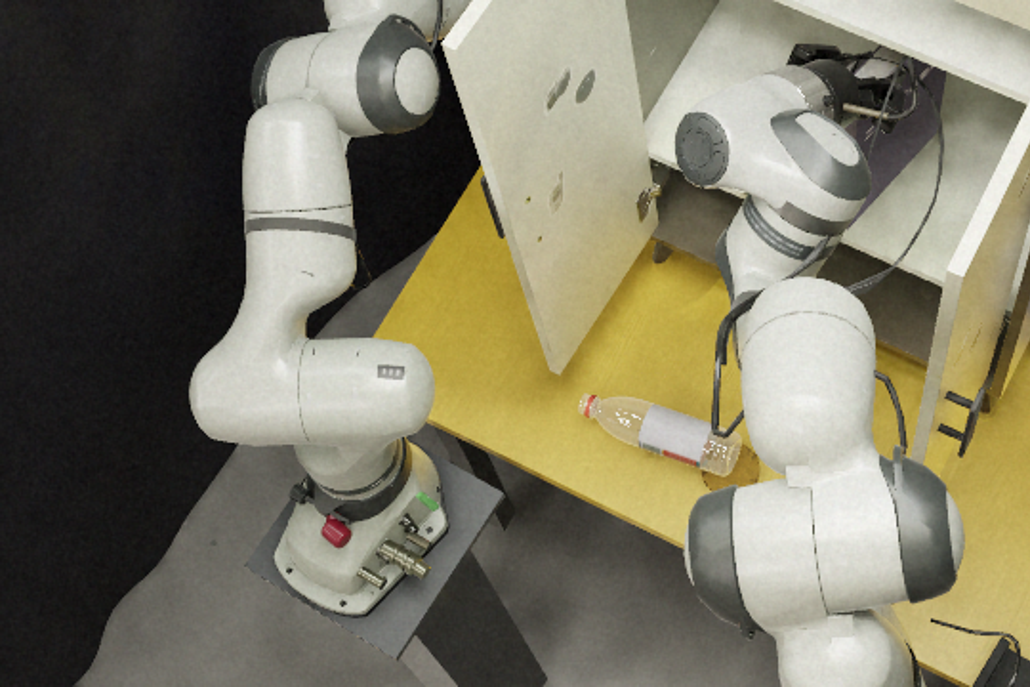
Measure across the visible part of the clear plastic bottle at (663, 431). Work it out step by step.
True size ~ 22.4 cm
Edge pixels: (579, 402), (737, 457)
Apparent size = sqrt((737 - 579)**2 + (457 - 402)**2) = 167 px
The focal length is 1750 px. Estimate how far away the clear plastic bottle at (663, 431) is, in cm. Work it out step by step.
Depth = focal length * true size / apparent size = 1750 * 22.4 / 167 = 234.7 cm
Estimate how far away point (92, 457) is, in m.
2.78
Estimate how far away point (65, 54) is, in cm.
234.9
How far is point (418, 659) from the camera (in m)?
2.51
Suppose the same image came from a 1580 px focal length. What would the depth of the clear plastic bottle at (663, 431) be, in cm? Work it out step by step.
Depth = focal length * true size / apparent size = 1580 * 22.4 / 167 = 211.9 cm
